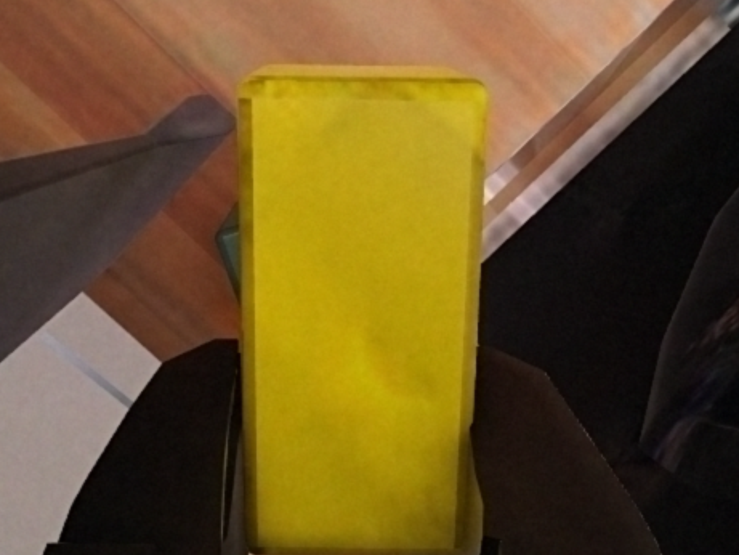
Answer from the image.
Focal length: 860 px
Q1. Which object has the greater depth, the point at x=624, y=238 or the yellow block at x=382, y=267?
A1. My answer is the point at x=624, y=238.

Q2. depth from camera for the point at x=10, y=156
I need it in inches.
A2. About 7.5 in.

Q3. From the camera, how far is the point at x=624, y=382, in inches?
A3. The camera is 16.0 in from the point at x=624, y=382.

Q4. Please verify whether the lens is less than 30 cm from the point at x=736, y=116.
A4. no

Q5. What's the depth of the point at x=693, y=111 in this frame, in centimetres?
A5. Around 53.0 cm.

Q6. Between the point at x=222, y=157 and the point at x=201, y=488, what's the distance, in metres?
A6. 0.111 m

